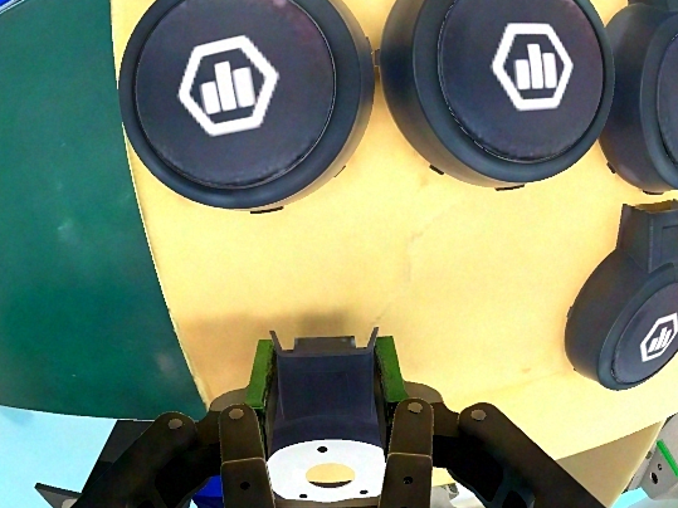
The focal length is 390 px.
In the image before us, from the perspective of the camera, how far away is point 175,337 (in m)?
0.304

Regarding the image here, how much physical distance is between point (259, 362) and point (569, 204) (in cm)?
15.0

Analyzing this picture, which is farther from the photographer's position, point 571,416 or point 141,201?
point 571,416

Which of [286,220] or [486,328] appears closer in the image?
[286,220]

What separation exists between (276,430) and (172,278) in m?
0.081

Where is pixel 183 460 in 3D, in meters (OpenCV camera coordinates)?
(-0.047, 0.064, 0.101)

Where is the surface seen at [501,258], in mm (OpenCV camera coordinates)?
(74, 3, 167)

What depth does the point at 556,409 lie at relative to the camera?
0.216 m

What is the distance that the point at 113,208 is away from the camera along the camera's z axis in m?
0.257

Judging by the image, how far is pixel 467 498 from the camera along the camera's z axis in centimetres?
68.5

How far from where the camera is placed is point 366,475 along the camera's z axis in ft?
0.517

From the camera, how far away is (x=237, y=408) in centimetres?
11.2

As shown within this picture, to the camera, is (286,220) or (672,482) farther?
(672,482)

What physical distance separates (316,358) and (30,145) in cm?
28.0

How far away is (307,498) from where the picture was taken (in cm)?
16.4

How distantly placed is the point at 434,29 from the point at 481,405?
0.378ft

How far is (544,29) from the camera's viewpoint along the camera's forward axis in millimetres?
99
